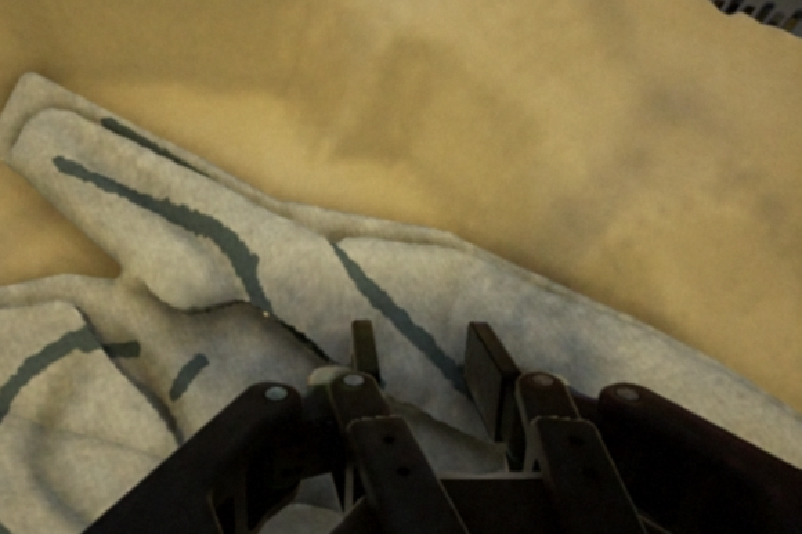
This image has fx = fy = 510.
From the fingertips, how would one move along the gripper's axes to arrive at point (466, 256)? right: 1.0 in, up: 0.7 in and forward: 1.7 in
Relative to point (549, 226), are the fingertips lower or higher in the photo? lower
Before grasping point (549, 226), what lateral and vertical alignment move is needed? right: 2.5 in and up: 1.1 in
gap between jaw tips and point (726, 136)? approx. 7.0 in
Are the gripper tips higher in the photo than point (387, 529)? yes
